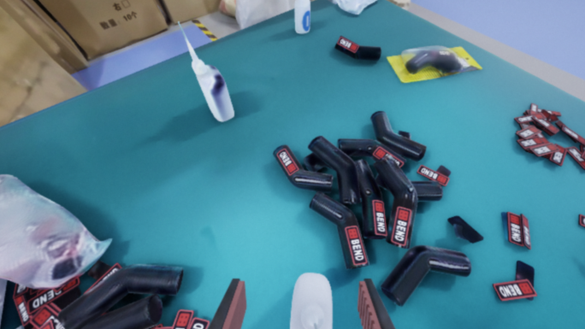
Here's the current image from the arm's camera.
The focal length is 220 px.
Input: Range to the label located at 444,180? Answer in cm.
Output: Roughly 25.5 cm
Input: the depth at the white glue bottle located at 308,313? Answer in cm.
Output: Roughly 13.9 cm
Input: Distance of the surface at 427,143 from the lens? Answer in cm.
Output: Roughly 28.9 cm
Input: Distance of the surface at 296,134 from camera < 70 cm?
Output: Yep
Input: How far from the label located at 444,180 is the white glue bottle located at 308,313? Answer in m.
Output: Roughly 0.221 m
